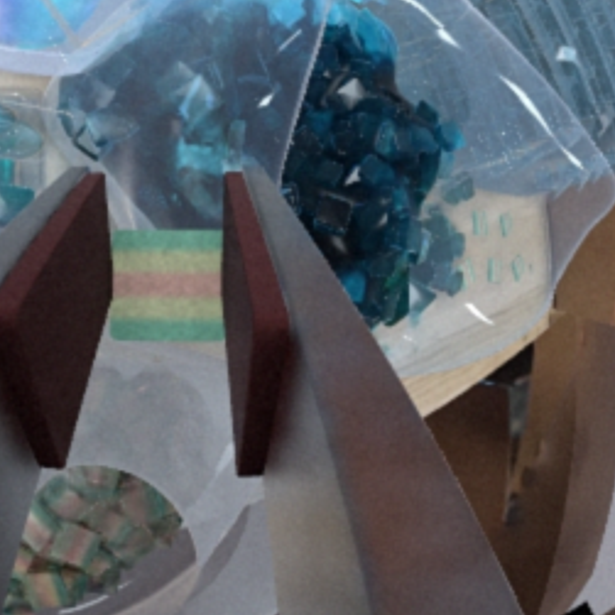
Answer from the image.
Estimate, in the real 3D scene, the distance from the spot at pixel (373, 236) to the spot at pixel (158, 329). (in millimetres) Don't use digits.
One hundred fifty-four millimetres.

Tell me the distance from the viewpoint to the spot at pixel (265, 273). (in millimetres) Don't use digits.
Forty-one millimetres.

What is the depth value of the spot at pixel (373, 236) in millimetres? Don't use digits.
Two hundred twelve millimetres.

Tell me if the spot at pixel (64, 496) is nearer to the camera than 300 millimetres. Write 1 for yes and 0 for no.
1

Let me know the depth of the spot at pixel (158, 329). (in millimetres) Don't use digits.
Seventy-five millimetres.

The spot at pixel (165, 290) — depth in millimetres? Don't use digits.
Seventy-five millimetres.

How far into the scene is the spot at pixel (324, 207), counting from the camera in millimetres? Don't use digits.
Two hundred seven millimetres.

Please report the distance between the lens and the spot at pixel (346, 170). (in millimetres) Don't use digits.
Two hundred eighteen millimetres.

